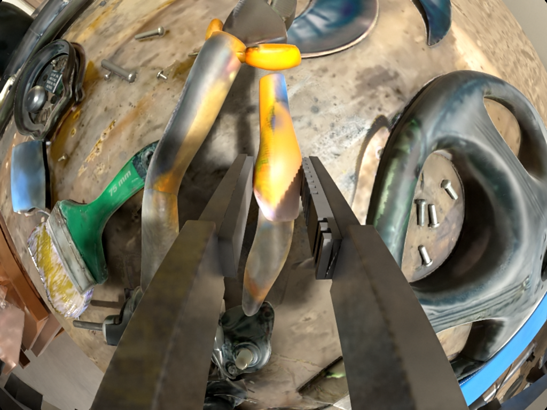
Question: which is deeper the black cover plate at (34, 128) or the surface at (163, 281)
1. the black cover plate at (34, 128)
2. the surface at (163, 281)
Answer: 1

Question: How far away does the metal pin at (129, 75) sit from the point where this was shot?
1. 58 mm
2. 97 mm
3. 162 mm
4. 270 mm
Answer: 3

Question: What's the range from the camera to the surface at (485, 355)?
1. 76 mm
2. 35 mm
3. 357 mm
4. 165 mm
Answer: 4

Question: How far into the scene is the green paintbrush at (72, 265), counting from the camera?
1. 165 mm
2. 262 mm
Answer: 1

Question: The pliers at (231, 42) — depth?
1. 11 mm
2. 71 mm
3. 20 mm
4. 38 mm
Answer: 2

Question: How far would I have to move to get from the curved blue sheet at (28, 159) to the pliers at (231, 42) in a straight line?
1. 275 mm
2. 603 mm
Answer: 1

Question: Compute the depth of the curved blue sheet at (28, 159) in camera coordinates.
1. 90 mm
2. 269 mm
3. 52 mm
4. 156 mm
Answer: 4

